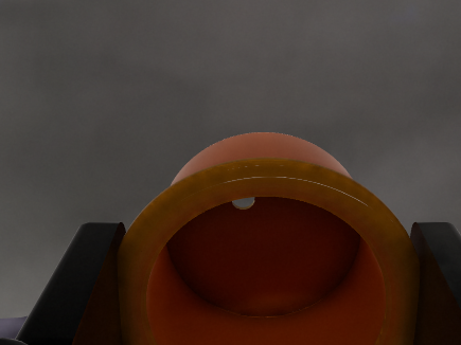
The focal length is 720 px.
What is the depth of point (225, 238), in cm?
14.3
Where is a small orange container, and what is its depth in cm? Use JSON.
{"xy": [268, 315], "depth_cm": 14.9}
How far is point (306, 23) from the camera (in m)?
0.195
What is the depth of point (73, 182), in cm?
21.0
